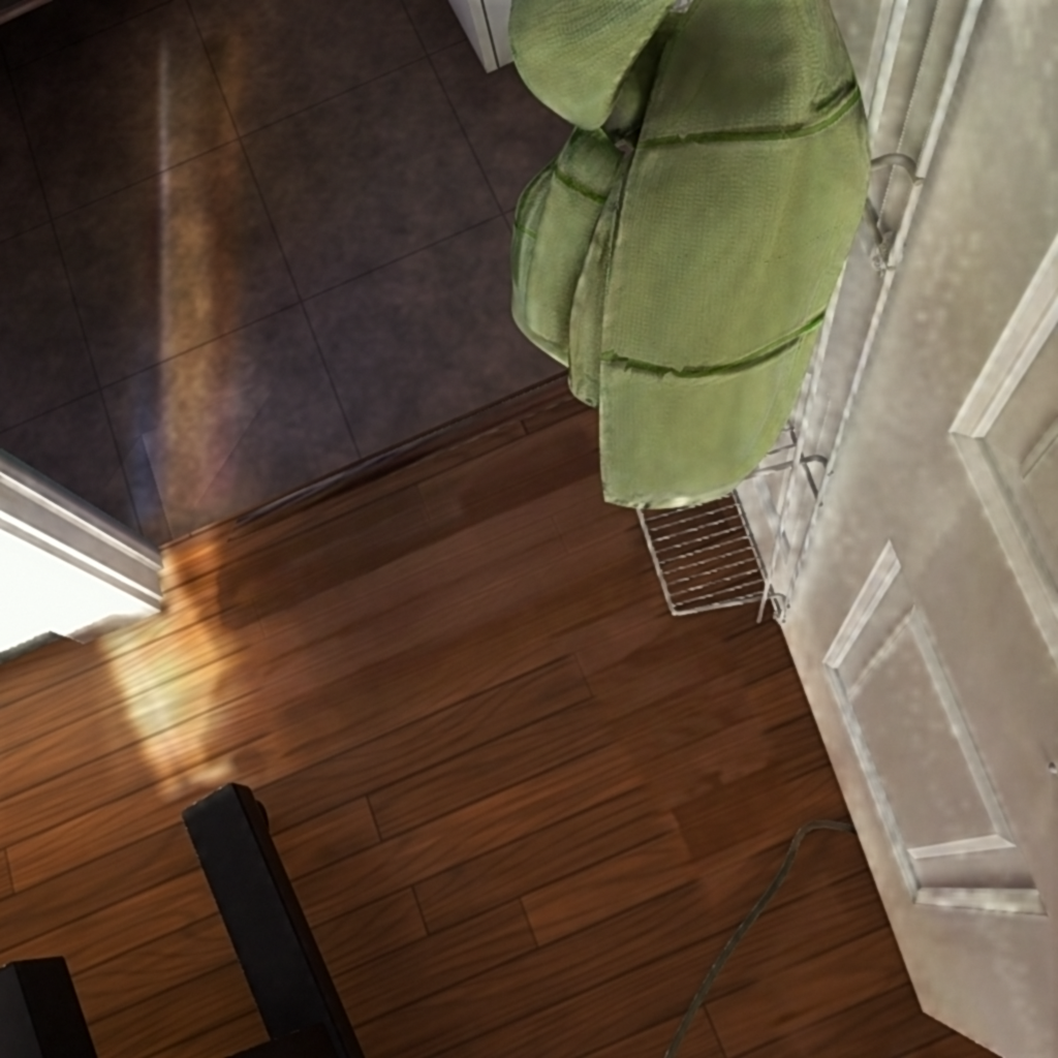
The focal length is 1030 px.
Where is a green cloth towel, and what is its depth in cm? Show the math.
Pixel: (694, 214)
Endpoints: (688, 7), (693, 505)
Size in pixels = √((693 - 688)² + (505 - 7)²) = 498 px
Actual size ≈ 20.0 cm
Distance = focal length · actual size / size in pixels = 1030 · 20.0 / 498 = 41.4 cm
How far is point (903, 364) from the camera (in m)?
0.514
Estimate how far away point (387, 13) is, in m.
1.565
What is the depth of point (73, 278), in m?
1.497
